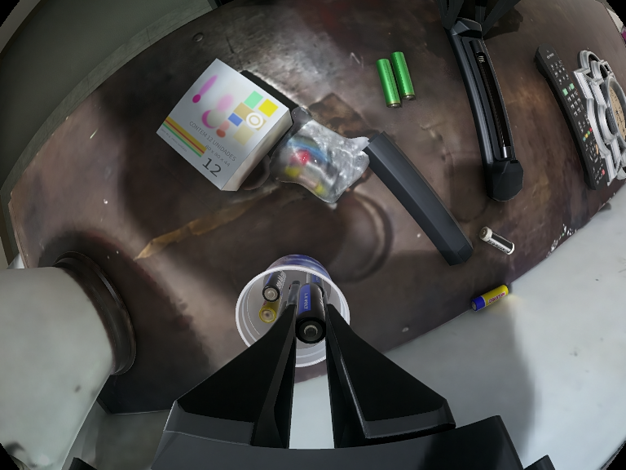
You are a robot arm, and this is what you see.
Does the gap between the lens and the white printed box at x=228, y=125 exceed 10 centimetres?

yes

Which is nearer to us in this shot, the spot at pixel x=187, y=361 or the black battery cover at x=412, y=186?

the black battery cover at x=412, y=186

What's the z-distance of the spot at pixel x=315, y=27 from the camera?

20.6 centimetres

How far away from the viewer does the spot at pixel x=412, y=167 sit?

21.8 centimetres

